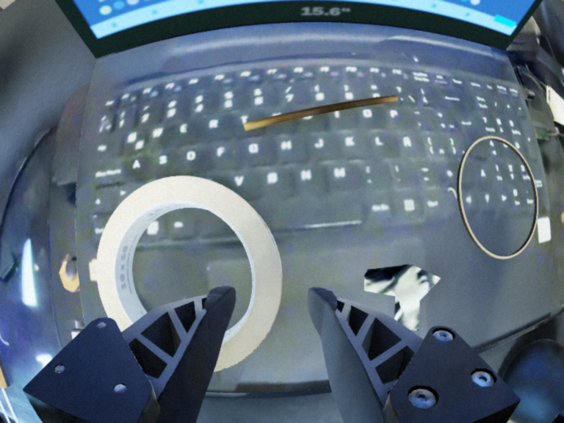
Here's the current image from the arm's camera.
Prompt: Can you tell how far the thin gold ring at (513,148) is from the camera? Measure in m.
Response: 0.151 meters

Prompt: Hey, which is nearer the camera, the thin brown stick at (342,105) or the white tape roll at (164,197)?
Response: The white tape roll

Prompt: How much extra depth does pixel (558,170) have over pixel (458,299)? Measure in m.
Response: 0.024 meters

